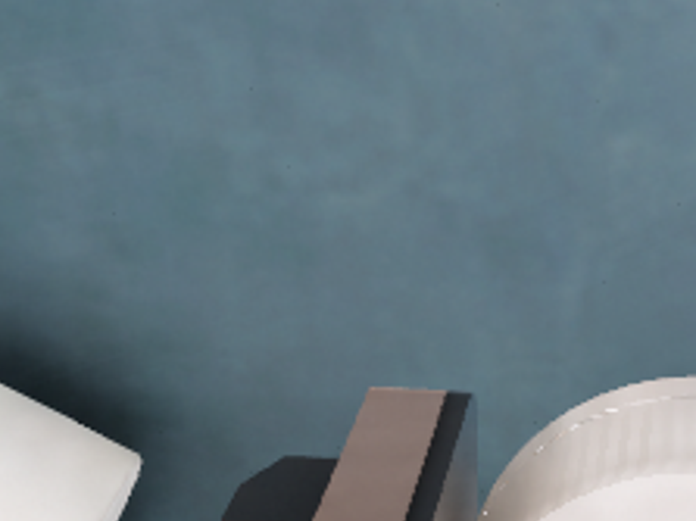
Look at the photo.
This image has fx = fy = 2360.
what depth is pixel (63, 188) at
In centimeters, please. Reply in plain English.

I'd say 28.5cm.

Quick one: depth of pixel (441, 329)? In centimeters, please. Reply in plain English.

That's 28.1cm.

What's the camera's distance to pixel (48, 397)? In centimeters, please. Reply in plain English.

29.4cm.

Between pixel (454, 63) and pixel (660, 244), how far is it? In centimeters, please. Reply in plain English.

About 3.2cm, straight-line.

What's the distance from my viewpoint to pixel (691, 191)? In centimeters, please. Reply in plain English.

27.0cm or so.

